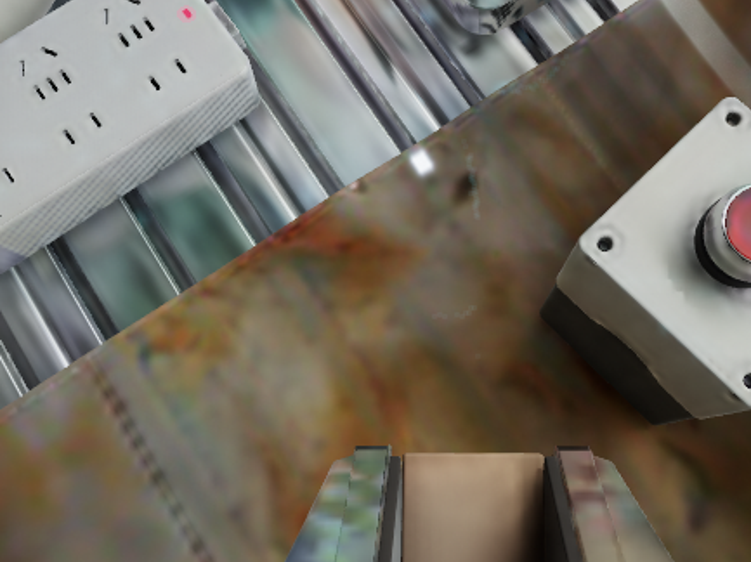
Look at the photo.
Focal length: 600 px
How much more forward travel do the fingers need to be level with the white power strip at pixel <122, 54>?
Approximately 8.7 inches
If I want the fingers aimed exactly at the white power strip at pixel <122, 54>, how do I shift them without going forward?
Left by 5.6 inches, then up by 1.7 inches
